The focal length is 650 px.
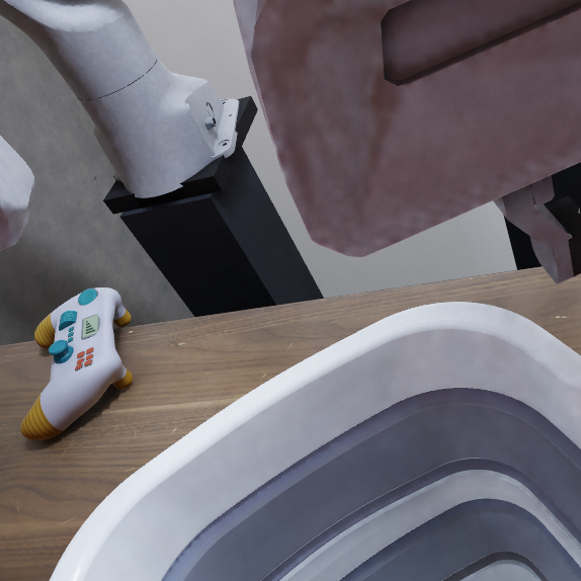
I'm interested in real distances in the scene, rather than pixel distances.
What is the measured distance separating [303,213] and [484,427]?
0.671ft

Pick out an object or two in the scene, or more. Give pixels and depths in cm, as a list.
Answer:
- game controller (95,362): 63.1 cm

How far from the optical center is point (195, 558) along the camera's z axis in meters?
0.311

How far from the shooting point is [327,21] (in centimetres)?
11.4

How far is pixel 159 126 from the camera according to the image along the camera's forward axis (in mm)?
839

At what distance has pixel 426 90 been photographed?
0.131m

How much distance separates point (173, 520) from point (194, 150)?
2.091 feet

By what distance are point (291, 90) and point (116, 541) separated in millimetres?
226

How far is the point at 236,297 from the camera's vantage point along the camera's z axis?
1.002m

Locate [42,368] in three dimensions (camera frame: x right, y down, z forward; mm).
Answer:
(-255, 80, 743)

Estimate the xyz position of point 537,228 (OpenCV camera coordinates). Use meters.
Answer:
(0.068, -0.017, 0.168)

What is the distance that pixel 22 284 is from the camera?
4.387 feet

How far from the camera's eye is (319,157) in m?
0.133

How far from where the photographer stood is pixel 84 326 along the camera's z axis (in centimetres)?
67.8
